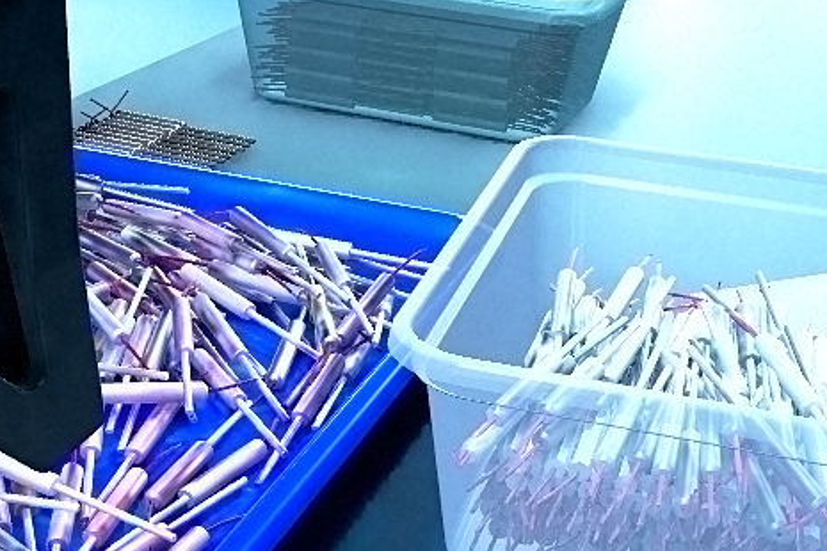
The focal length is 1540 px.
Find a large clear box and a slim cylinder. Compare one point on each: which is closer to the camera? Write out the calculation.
Large clear box: pixel (401, 71), depth ≈ 73.3 cm
Slim cylinder: pixel (237, 214), depth ≈ 53.9 cm
Depths: 53.9 < 73.3
Answer: slim cylinder
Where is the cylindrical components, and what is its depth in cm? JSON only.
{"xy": [618, 358], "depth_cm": 42.7}
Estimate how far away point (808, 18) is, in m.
1.002
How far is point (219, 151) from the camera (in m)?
0.688
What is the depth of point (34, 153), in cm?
22.3
